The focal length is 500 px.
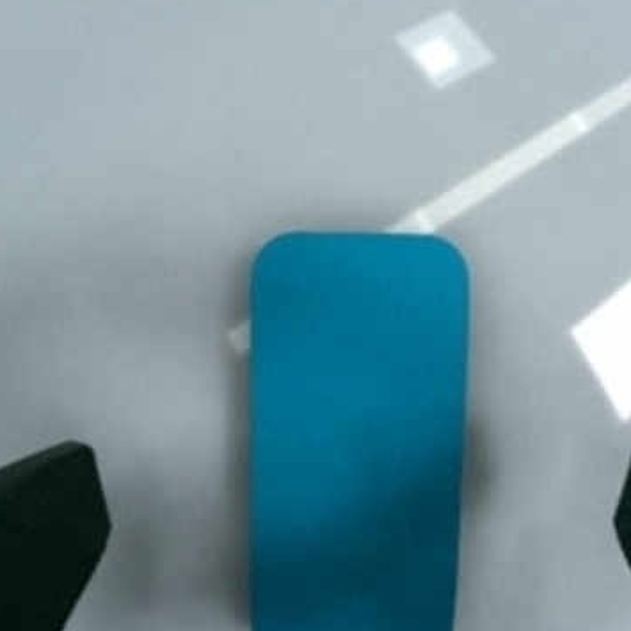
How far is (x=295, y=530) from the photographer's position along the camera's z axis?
10.6 cm

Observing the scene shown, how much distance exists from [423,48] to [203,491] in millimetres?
138

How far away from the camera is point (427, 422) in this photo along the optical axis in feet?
0.345

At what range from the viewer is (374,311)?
0.107 meters

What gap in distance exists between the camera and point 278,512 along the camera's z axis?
0.107m

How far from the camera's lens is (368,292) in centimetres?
10.8

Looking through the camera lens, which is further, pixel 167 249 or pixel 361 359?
pixel 167 249

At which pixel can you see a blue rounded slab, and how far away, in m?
(374, 464), 0.106 m

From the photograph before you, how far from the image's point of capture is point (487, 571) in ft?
0.386

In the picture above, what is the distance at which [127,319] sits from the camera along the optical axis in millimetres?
130

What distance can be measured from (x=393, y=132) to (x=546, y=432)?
9.0 centimetres

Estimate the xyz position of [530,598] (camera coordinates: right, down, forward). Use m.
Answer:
(0.059, 0.081, 0.116)

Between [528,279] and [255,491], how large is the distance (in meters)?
0.086

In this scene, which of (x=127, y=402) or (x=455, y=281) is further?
(x=127, y=402)

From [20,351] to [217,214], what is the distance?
74 mm

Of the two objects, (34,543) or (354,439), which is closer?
(34,543)

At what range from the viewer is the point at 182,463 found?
0.126 m

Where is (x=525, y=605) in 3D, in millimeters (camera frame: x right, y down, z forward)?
(57, 83, 116)
